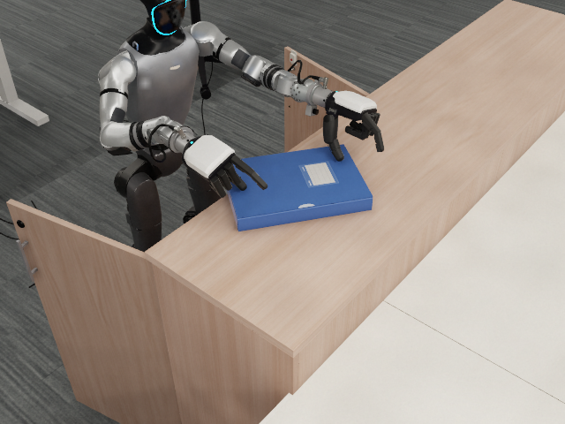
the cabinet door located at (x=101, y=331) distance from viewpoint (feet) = 5.8
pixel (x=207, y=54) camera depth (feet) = 6.0
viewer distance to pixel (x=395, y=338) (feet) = 4.7
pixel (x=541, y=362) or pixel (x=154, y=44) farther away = pixel (x=154, y=44)
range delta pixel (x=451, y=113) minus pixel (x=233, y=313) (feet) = 1.8
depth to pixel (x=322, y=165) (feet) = 5.3
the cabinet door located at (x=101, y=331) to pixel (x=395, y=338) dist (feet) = 2.6
